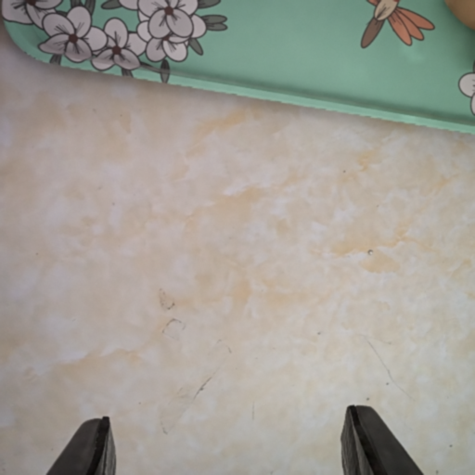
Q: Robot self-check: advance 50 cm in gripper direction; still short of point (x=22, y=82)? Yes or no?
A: No
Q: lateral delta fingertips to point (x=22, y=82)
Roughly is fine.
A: 12 cm to the left
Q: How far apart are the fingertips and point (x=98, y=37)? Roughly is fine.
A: 27 cm
